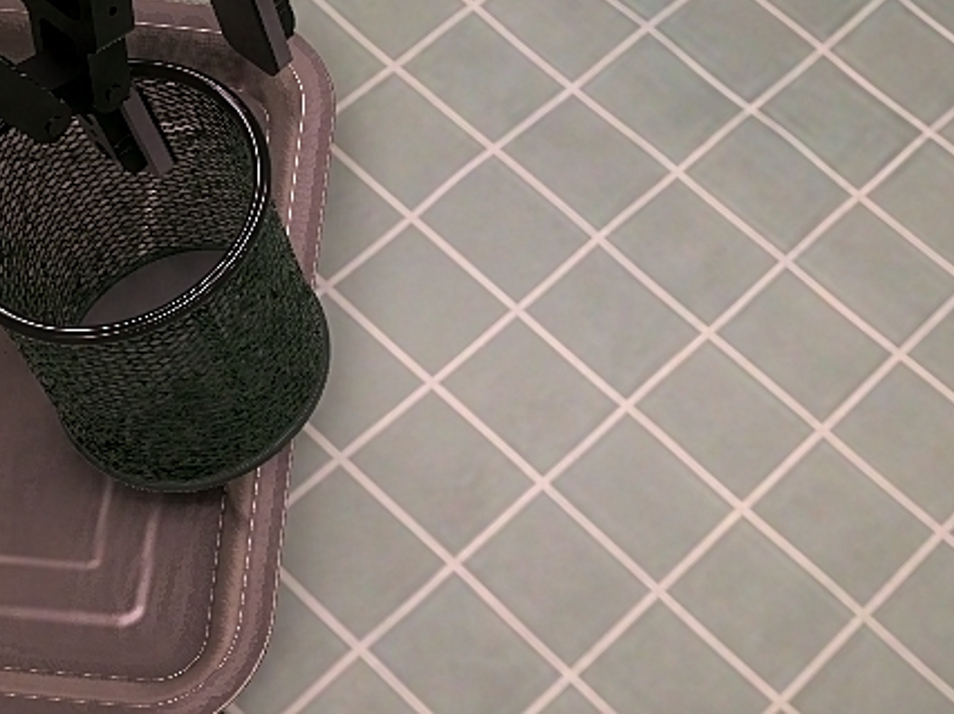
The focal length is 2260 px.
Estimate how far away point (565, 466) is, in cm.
69.4
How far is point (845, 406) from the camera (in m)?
0.711
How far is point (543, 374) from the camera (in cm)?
71.1
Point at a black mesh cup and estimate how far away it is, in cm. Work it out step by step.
Position in the image: (166, 401)
Opposite edges: (13, 341), (283, 225)
Size in the image = √((283 - 13)² + (341 - 225)²) = 294 px
Real size ≈ 8.1 cm
Depth = focal length × real size / size in the image = 2260 × 8.1 / 294 = 62.3 cm
